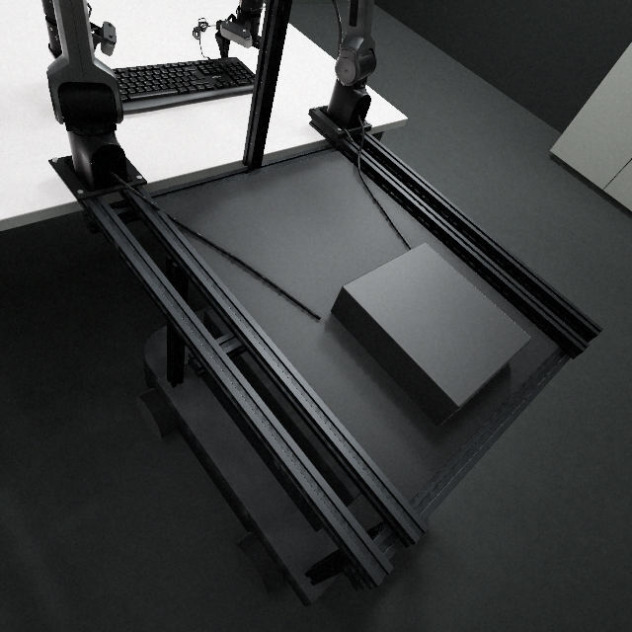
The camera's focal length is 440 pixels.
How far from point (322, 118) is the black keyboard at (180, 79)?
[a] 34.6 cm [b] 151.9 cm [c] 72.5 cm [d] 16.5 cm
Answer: a
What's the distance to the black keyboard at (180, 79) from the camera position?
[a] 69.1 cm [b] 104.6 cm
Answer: b
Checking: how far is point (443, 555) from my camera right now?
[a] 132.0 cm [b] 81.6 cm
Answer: a
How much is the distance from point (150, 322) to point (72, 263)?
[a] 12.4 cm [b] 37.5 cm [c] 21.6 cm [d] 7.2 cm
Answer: b
